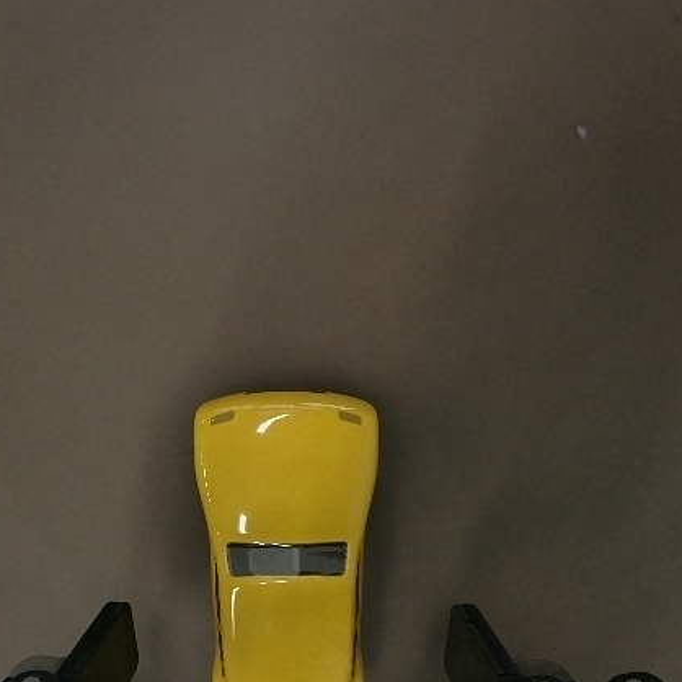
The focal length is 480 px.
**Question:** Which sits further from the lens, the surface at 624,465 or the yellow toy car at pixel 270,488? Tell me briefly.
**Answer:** Probably the surface at 624,465.

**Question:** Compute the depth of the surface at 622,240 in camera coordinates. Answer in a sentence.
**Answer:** I'd say 149 millimeters.

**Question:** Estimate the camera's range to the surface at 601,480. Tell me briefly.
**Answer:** Roughly 145 millimeters.

